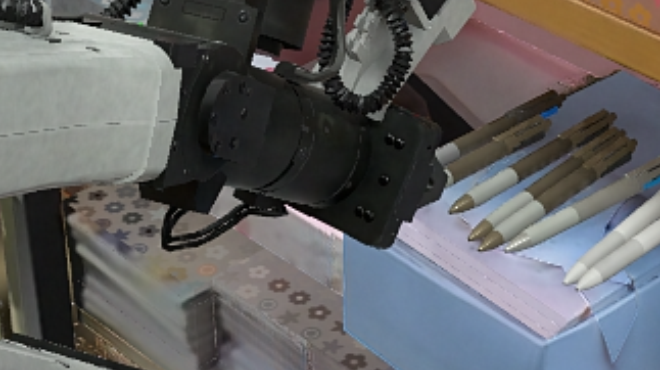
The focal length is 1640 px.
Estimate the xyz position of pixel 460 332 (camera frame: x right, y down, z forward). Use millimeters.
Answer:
(69, 78, 869)

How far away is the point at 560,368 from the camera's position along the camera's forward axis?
0.828 m

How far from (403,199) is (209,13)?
14.3 centimetres

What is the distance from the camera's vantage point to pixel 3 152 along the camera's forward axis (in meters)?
0.552

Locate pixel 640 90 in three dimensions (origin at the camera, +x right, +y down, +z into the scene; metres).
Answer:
(0.192, -0.058, 1.002)

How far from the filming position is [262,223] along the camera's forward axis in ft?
3.360

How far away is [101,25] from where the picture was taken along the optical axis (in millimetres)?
675

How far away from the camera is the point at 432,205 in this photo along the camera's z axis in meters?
0.903

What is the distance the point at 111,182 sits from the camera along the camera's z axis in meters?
0.626

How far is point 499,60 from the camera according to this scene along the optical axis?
3.837ft

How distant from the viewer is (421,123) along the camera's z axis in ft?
2.583

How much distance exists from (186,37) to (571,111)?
0.374 metres
